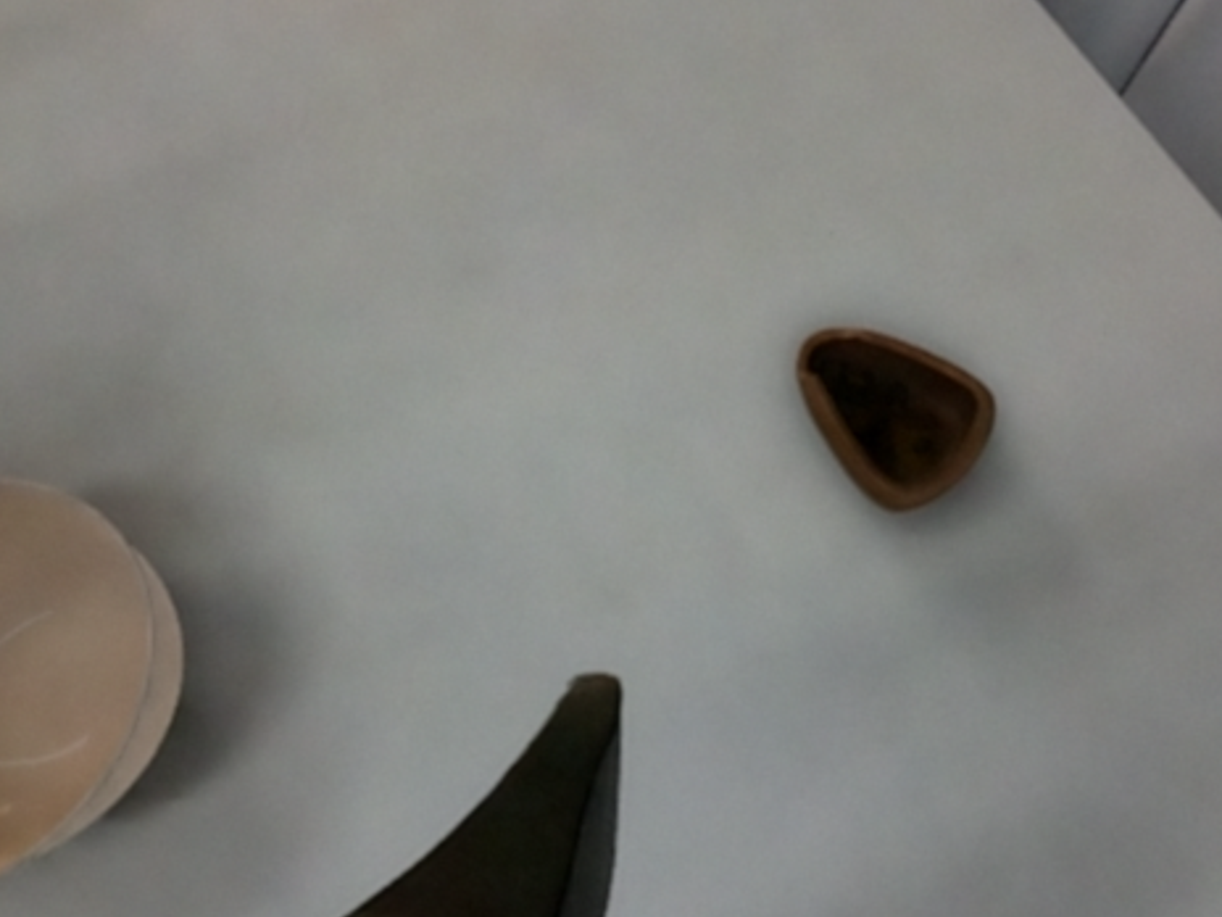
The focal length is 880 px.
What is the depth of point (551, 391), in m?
0.428
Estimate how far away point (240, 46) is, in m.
0.489
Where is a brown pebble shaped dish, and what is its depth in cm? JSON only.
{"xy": [862, 465], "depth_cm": 39.0}
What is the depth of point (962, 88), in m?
0.492
